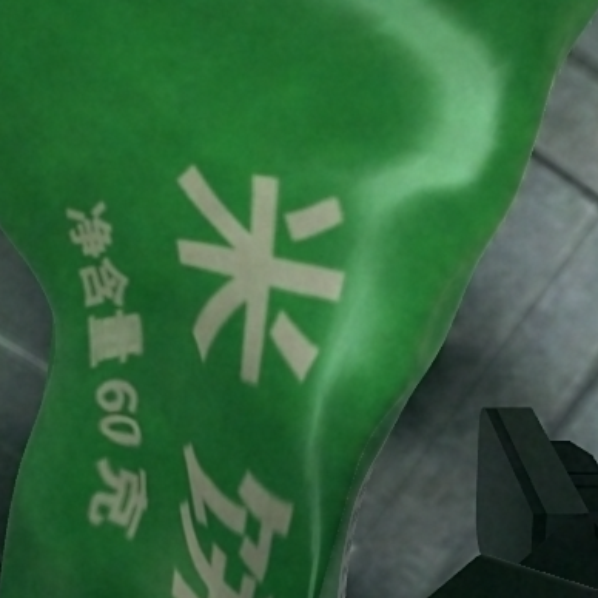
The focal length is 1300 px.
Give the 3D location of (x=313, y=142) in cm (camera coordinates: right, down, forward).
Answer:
(0.2, -1.8, 15.2)

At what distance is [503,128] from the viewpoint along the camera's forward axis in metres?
0.148

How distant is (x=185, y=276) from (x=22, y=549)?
5.8 centimetres

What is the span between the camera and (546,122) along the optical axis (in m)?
0.204

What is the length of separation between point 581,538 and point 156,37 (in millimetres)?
75

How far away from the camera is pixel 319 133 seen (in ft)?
0.498

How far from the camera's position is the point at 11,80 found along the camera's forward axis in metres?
0.165

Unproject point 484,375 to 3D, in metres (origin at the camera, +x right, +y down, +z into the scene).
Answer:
(0.031, 0.012, 0.217)

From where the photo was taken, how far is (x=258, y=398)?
0.492 feet

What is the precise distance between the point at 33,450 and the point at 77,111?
5.8 centimetres

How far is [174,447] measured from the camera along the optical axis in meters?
0.160

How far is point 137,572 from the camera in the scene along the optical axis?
0.553 feet

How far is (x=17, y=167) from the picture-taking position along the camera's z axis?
17.2 cm

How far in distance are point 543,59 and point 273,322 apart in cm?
4.3

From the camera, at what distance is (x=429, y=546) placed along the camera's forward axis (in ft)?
0.739

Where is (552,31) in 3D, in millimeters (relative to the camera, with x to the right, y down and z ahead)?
(29, -31, 148)

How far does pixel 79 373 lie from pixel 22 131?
0.117ft
